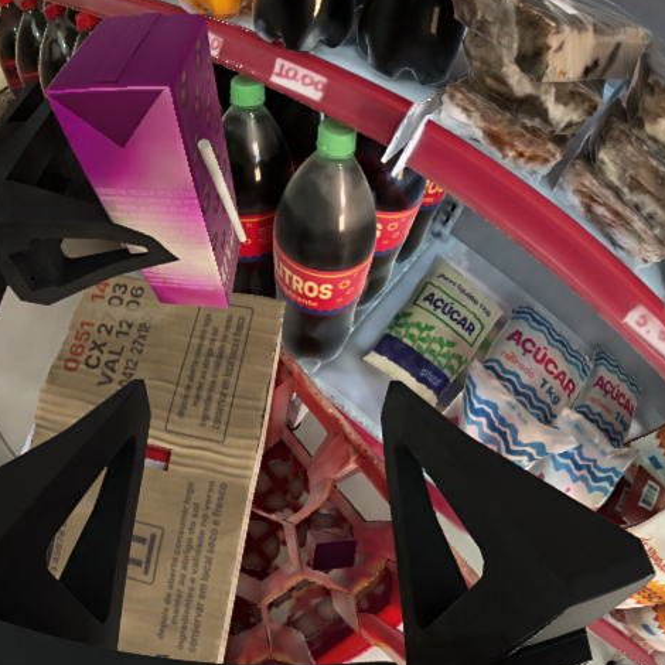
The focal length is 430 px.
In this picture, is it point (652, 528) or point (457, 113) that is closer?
point (457, 113)

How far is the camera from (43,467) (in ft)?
0.19

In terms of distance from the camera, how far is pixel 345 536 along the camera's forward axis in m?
0.56

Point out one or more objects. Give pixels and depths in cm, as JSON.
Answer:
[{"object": "purple drink pack", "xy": [136, 109], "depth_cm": 9.4}]

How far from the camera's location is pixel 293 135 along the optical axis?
41.4 centimetres

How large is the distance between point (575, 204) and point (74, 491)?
0.28 meters

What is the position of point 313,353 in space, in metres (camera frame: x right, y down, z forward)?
(-0.023, 0.025, 0.523)

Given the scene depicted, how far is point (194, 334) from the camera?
0.983 feet

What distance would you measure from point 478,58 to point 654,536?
1.581 feet

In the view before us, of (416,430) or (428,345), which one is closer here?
(416,430)

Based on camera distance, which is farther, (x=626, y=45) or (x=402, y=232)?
(x=402, y=232)

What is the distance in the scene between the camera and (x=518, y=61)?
0.548ft

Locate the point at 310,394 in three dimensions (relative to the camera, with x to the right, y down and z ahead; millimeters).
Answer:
(-21, 59, 413)

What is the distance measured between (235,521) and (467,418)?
268mm

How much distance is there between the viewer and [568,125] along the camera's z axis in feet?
0.65

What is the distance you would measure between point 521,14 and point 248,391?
0.892 feet

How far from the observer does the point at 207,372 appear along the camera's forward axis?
11.31 inches

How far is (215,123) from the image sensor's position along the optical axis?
0.14 meters
